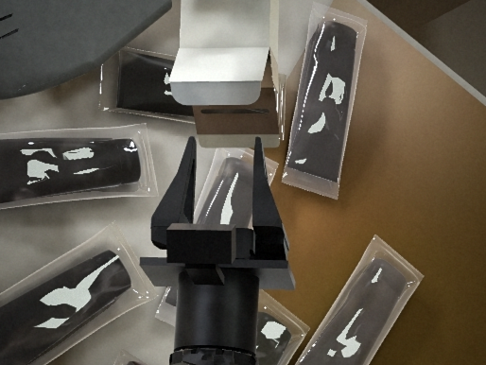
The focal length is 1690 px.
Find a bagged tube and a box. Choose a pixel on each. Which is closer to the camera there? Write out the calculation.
Bagged tube: at (90, 281), depth ≈ 132.0 cm
Box: at (212, 74), depth ≈ 113.8 cm
Depths: 113.8 < 132.0
Answer: box
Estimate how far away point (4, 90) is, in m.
0.934
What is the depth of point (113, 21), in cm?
94.7
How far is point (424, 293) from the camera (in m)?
1.490
